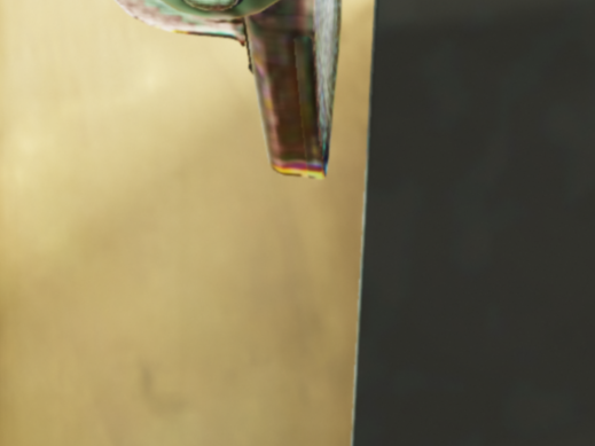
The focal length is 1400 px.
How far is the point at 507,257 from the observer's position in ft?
0.454

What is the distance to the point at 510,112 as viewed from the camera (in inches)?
5.44

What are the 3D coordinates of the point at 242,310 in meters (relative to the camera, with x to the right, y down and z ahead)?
(-0.011, 0.017, 0.278)

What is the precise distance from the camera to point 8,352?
283 mm

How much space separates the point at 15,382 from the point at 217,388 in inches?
1.61

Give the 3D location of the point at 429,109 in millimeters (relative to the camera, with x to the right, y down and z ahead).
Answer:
(13, -11, 139)

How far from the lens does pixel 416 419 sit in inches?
5.50

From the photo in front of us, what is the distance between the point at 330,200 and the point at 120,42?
52mm

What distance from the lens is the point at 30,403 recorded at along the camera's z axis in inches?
11.15

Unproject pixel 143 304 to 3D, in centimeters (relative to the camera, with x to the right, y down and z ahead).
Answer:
(-3.1, 1.6, 28.0)

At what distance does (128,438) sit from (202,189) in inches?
2.04

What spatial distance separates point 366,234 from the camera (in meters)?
0.140

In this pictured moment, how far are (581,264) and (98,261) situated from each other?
0.159 metres

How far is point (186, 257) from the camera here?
279mm

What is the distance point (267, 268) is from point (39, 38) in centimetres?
6.5

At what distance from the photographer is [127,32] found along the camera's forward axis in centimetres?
28.0

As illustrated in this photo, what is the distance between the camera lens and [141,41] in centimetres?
28.0
